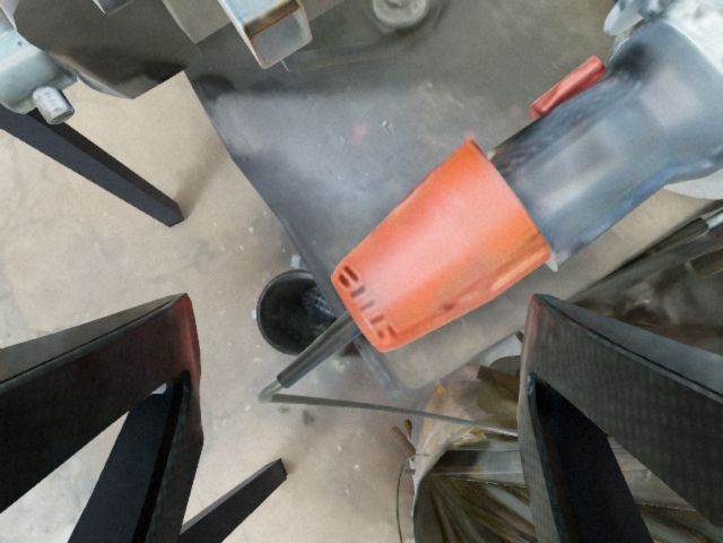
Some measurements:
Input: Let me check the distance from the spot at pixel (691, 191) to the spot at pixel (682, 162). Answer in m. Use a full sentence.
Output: distance from the spot at pixel (691, 191) to the spot at pixel (682, 162) is roughly 0.068 m
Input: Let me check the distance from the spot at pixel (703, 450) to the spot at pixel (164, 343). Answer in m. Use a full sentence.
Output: distance from the spot at pixel (703, 450) to the spot at pixel (164, 343) is roughly 0.058 m
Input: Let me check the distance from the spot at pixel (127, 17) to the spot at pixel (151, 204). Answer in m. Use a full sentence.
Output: distance from the spot at pixel (127, 17) to the spot at pixel (151, 204) is roughly 0.943 m
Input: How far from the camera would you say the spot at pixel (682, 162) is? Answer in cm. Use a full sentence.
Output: Looking through the camera, the spot at pixel (682, 162) is about 25.2 cm away.
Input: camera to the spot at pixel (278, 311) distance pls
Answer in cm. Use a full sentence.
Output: Relative to the camera, the spot at pixel (278, 311) sits at a depth of 118.7 cm.
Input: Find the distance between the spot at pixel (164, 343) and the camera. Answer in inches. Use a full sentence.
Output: The camera sees the spot at pixel (164, 343) at a depth of 2.8 in.
